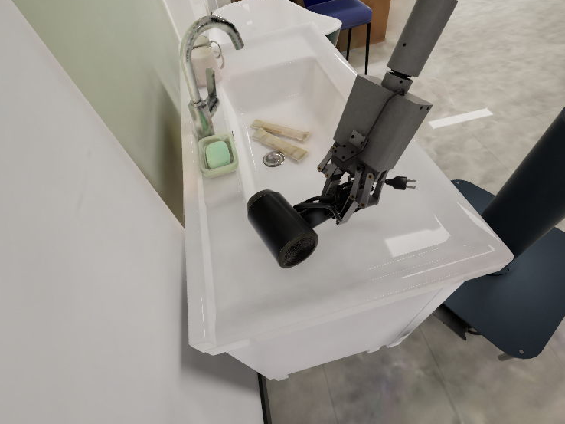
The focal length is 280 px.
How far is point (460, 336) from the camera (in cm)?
96.3
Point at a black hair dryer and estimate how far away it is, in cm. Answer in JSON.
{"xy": [277, 225], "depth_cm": 40.5}
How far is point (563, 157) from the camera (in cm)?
59.4
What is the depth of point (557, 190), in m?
0.64
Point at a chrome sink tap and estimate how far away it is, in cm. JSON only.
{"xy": [204, 125], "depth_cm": 67.3}
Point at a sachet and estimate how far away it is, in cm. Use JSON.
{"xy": [298, 134], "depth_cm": 88.5}
